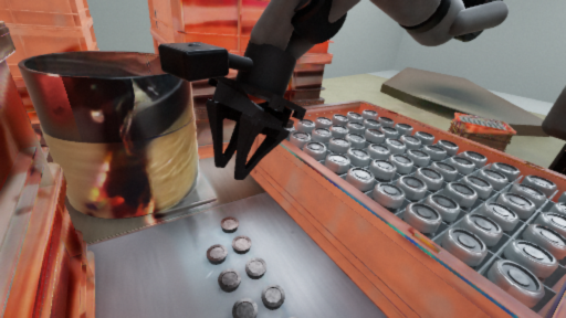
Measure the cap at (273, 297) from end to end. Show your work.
True span ≈ 2.4 cm
Edges: (260, 297), (284, 297)
Span in pixels = 284 − 260 = 24 px
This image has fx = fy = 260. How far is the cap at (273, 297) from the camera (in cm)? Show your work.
Distance from the camera = focal length × true span ÷ span in pixels = 260 × 2.4 ÷ 24 = 26.0 cm
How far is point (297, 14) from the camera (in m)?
0.238
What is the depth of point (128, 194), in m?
0.323
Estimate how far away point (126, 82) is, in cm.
26.7
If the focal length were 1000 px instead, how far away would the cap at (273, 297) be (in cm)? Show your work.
Distance from the camera = focal length × true span ÷ span in pixels = 1000 × 2.4 ÷ 24 = 100.0 cm
